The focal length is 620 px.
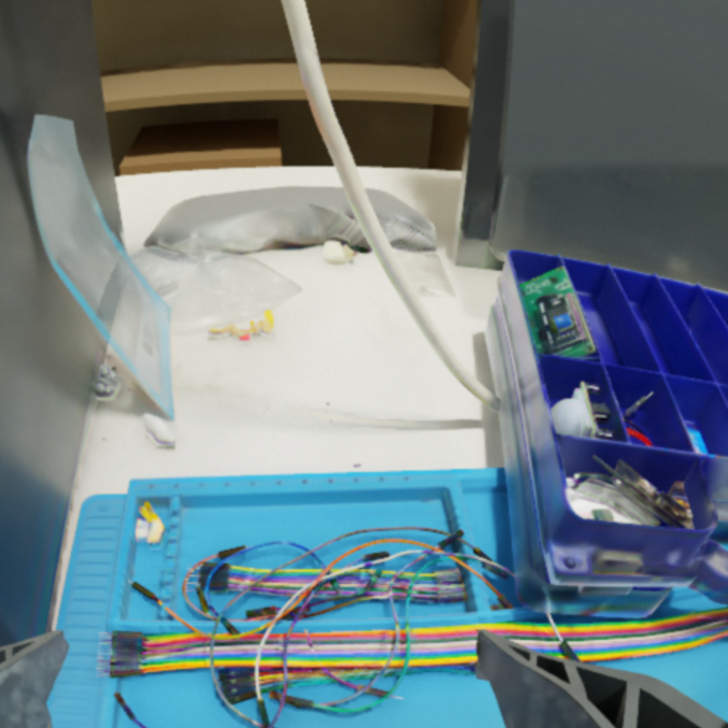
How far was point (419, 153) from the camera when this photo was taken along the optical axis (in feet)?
4.68

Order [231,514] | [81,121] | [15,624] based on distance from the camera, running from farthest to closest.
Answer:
[81,121] → [231,514] → [15,624]

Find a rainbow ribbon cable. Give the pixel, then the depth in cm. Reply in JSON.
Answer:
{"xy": [621, 639], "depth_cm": 23.3}

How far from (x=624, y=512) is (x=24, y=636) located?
23.4 cm

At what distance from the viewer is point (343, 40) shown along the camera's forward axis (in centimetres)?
123.3

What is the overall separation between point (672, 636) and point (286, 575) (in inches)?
6.96

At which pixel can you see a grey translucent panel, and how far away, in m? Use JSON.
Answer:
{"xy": [724, 87], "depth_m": 0.345}

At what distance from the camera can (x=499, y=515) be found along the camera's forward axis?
11.27 inches

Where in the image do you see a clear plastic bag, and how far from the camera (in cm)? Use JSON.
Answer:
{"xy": [199, 288], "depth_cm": 39.6}

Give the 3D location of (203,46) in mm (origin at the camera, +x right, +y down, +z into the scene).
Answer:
(-316, -700, 1194)

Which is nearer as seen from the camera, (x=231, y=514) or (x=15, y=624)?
(x=15, y=624)

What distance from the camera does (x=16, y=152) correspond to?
21.1 cm

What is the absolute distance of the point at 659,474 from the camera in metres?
0.24

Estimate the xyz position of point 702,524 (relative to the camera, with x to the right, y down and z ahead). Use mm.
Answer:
(137, 57, 216)

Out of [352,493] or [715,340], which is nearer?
[352,493]

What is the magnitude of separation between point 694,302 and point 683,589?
0.618ft

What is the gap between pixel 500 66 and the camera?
39.2cm

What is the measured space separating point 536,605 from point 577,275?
0.20m

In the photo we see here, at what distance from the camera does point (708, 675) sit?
8.84 inches

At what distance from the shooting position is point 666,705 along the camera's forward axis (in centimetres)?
7.1
